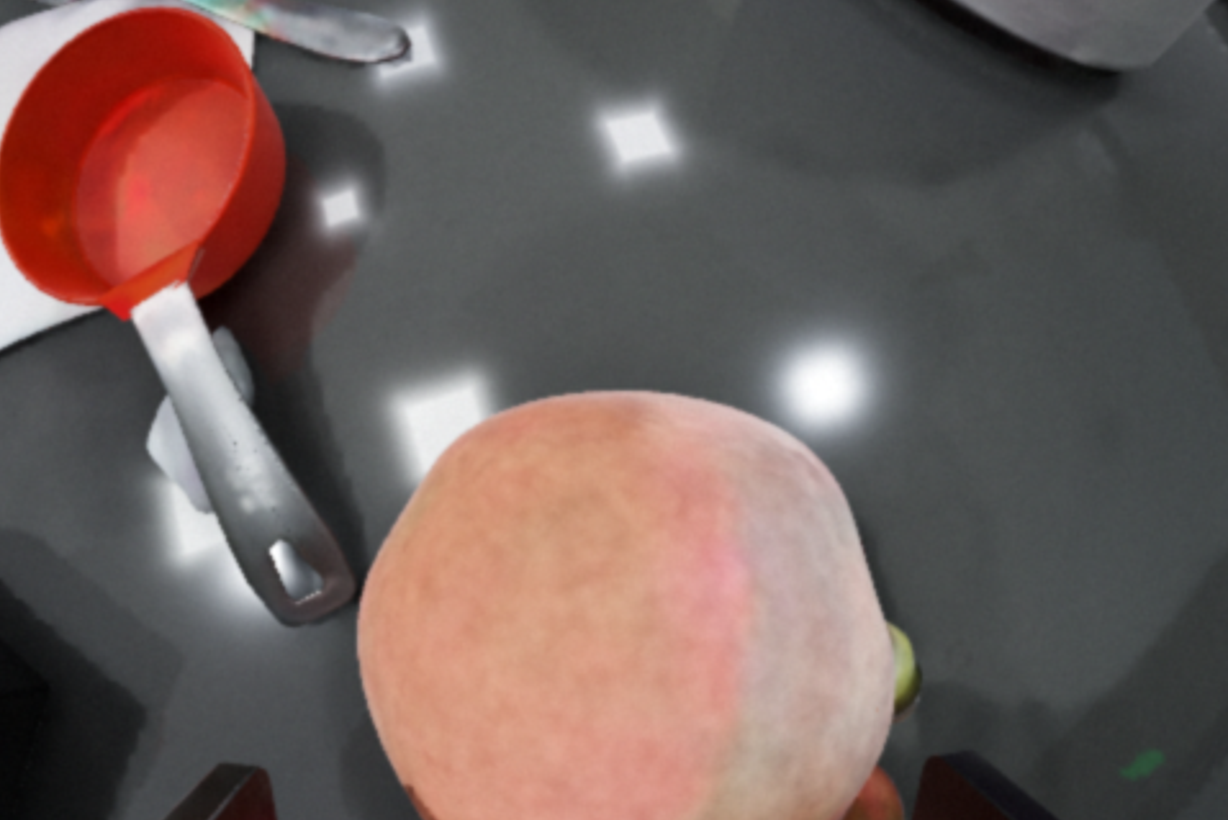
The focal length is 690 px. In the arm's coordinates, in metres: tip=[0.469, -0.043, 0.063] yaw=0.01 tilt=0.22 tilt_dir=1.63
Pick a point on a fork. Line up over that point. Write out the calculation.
Fork: at (265, 19)
Spot straight below the gripper: (587, 728)
Offset right in the image ≈ -0.093 m
Offset up in the image ≈ 0.192 m
Image right, in the arm's axes = (cos(yaw), sin(yaw)) = (cos(0.01), sin(0.01)) = (1.000, 0.010)
Image up, in the arm's axes = (-sin(yaw), cos(yaw)) = (-0.010, 1.000)
Move = offset right * image right + offset up * image up = -0.093 * (1.000, 0.010) + 0.192 * (-0.010, 1.000) = (-0.095, 0.191) m
Target = tip + move = (0.469, -0.043) + (-0.095, 0.191) = (0.374, 0.148) m
Length of the move = sqrt((-0.095)^2 + 0.191^2) = 0.213 m
Already lined up (within 0.02 m)? 0.213 >= 0.02, so no
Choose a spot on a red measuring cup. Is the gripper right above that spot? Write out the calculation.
Red measuring cup: at (140, 209)
Spot straight below the gripper: (587, 728)
Offset right in the image ≈ -0.114 m
Offset up in the image ≈ 0.122 m
Image right, in the arm's axes = (cos(yaw), sin(yaw)) = (cos(0.01), sin(0.01)) = (1.000, 0.010)
Image up, in the arm's axes = (-sin(yaw), cos(yaw)) = (-0.010, 1.000)
Move = offset right * image right + offset up * image up = -0.114 * (1.000, 0.010) + 0.122 * (-0.010, 1.000) = (-0.115, 0.121) m
Target = tip + move = (0.469, -0.043) + (-0.115, 0.121) = (0.354, 0.078) m
Length of the move = sqrt((-0.115)^2 + 0.121^2) = 0.167 m
Lined up (within 0.02 m)? 0.167 >= 0.02, so no
